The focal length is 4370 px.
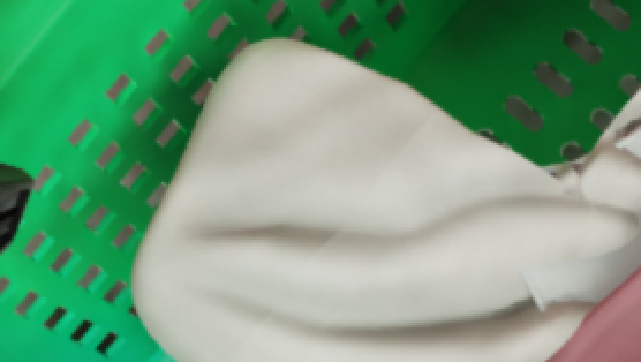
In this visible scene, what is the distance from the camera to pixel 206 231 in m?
0.772

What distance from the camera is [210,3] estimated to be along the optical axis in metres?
0.812

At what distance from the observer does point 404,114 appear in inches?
30.31

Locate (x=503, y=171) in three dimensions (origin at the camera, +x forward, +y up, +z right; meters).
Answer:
(0.765, 0.002, 0.032)

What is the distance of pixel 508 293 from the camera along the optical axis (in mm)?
771

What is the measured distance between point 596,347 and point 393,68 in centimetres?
13.1

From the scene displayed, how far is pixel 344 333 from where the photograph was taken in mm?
766

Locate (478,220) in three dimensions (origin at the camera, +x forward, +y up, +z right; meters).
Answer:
(0.764, -0.007, 0.028)

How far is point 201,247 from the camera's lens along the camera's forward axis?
77.0cm

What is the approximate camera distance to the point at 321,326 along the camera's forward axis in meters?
0.768

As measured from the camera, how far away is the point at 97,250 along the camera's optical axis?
0.827 m

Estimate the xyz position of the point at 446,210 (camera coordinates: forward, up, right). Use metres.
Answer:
(0.766, -0.005, 0.022)

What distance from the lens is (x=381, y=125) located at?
0.770 m

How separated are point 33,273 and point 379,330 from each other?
3.13 inches
